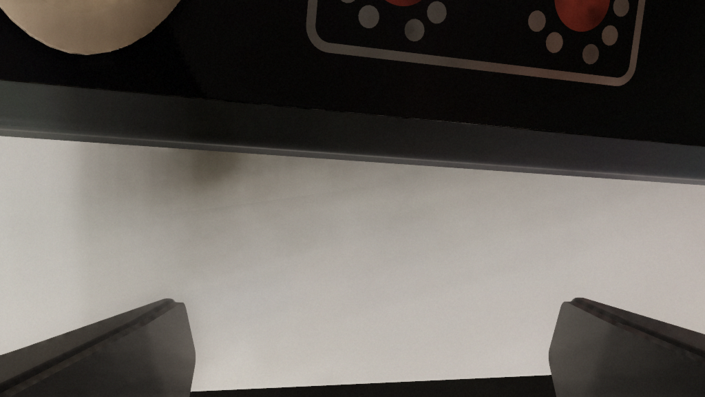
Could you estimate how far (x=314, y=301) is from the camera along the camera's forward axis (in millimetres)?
140

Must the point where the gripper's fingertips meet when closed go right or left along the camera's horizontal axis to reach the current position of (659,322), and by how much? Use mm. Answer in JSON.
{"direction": "right", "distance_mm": 27}

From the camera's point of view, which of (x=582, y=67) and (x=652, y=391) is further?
(x=582, y=67)

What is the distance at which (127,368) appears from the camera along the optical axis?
7.4 cm

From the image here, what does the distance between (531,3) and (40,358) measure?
0.110m

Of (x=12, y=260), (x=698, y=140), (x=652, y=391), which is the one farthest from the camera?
(x=698, y=140)

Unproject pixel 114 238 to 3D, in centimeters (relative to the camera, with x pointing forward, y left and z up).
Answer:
(12.6, 3.8, -0.6)

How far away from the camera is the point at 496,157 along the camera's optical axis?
0.145 m

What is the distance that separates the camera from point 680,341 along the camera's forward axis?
0.067m

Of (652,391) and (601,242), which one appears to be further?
(601,242)

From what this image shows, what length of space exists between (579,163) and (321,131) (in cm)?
5.3

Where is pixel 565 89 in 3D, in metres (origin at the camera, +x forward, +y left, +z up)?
(0.148, -0.040, 0.020)

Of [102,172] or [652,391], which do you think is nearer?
[652,391]

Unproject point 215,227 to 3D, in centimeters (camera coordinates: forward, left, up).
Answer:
(13.2, 2.3, -0.5)

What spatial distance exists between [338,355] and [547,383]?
77.3cm

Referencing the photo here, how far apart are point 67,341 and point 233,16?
6.9cm

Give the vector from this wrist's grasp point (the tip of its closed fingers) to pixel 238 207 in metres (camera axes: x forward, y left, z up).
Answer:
(0.032, 0.022, 0.015)

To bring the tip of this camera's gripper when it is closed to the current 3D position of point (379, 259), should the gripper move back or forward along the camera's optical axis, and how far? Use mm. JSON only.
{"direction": "forward", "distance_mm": 43}

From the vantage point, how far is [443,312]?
15.0 cm

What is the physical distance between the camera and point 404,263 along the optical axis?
14.6 centimetres

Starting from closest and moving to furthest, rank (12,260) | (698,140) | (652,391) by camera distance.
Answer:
(652,391) → (12,260) → (698,140)

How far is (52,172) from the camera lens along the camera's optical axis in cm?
12.1

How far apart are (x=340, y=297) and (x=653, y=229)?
0.071 m

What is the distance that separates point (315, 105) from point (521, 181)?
0.046 m

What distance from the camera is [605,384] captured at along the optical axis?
0.081 metres

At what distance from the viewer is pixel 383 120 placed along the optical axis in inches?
5.33

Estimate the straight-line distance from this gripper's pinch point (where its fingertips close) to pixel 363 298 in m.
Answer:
0.043
